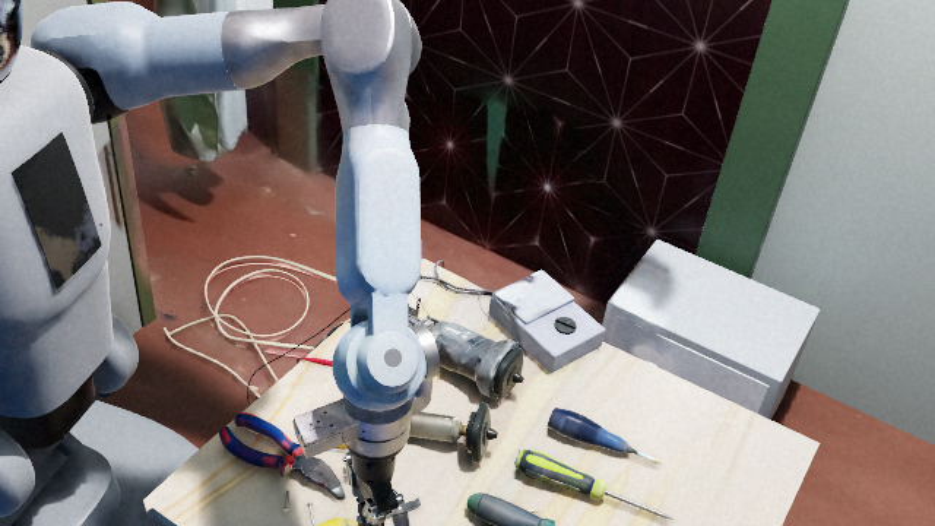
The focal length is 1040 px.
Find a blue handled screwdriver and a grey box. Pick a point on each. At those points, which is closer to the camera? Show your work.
Blue handled screwdriver: at (576, 424), depth ≈ 141.2 cm
Grey box: at (557, 313), depth ≈ 156.7 cm
Compare the depths: 141.2 < 156.7
Answer: blue handled screwdriver
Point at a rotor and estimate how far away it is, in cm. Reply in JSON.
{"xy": [421, 428], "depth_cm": 138.8}
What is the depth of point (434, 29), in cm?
223.4
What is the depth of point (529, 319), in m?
1.54
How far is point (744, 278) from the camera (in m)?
2.11
